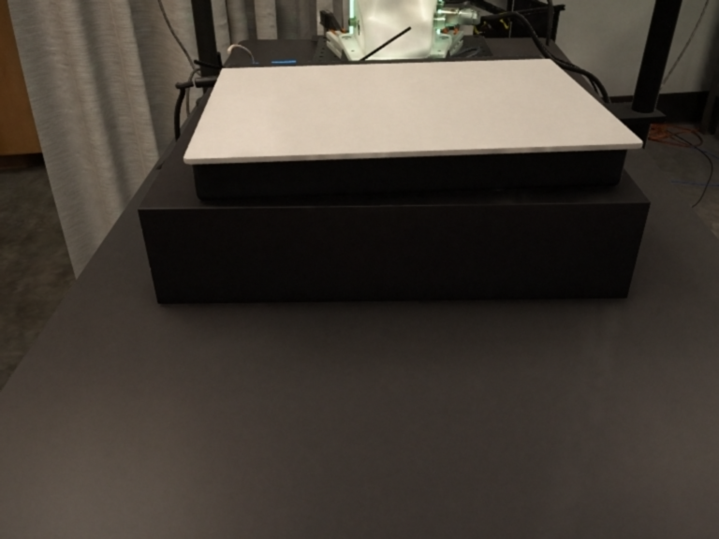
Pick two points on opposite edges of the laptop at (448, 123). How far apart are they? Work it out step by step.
Real size: about 33.8 cm
Opposite edges: (193, 133), (615, 117)
Size in the image = sqrt((615 - 193)^2 + (133 - 117)^2) = 422 px
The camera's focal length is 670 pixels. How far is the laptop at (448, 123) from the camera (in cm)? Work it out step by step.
Distance from the camera = focal length * real size / size in the image = 670 * 33.8 / 422 = 53.7 cm
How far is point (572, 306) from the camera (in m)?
0.566
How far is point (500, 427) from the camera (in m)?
0.452
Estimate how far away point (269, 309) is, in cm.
56.8
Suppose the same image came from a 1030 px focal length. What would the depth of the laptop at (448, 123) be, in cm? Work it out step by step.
Distance from the camera = focal length * real size / size in the image = 1030 * 33.8 / 422 = 82.5 cm
